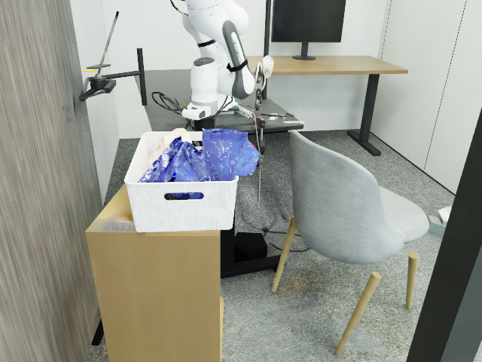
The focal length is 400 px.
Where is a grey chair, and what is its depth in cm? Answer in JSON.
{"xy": [363, 228], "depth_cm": 136.8}
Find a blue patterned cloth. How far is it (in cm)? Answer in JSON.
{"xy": [232, 161], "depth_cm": 108.2}
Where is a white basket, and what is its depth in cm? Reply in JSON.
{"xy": [205, 211], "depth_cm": 105.4}
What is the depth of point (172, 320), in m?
1.220
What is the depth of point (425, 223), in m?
1.554
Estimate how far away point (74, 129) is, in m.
1.376
